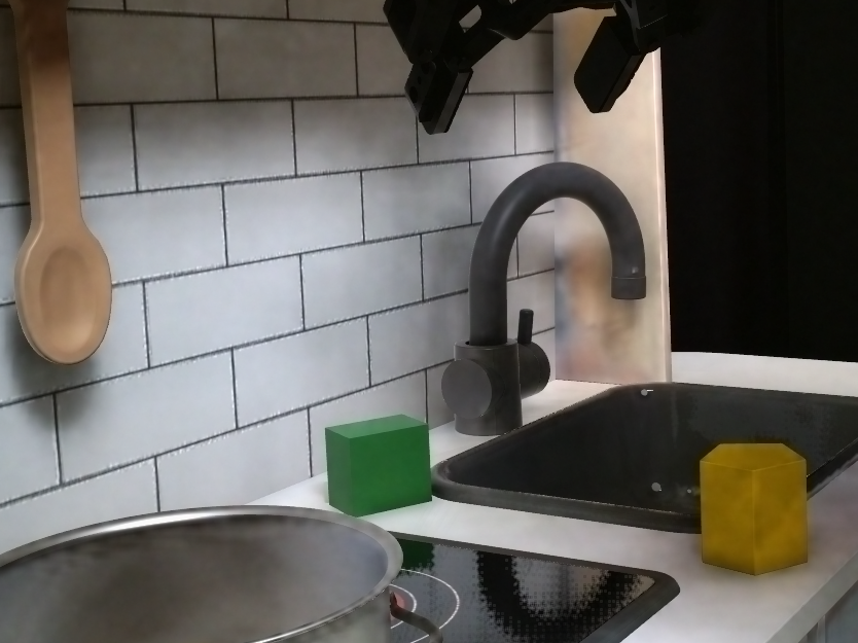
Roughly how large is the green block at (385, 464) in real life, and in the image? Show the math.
Actual size: about 4.6 cm
Opposite edges: (327, 468), (429, 462)
Apparent size = sqrt((429 - 327)^2 + (468 - 462)^2) = 102 px
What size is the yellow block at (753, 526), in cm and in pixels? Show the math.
Actual size: about 5.3 cm
Opposite edges: (752, 443), (755, 576)
Apparent size = sqrt((755 - 752)^2 + (576 - 443)^2) = 133 px
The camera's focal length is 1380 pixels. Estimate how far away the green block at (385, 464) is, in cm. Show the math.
Distance from the camera = focal length * actual size / apparent size = 1380 * 4.6 / 102 = 62.2 cm
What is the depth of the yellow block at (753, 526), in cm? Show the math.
Distance from the camera = focal length * actual size / apparent size = 1380 * 5.3 / 133 = 55.0 cm
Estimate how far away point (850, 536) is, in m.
0.56
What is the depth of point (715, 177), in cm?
217.1
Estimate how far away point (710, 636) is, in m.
0.46
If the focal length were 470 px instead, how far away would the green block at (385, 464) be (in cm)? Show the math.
Distance from the camera = focal length * actual size / apparent size = 470 * 4.6 / 102 = 21.2 cm
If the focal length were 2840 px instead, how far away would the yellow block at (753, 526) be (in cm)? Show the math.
Distance from the camera = focal length * actual size / apparent size = 2840 * 5.3 / 133 = 113.2 cm
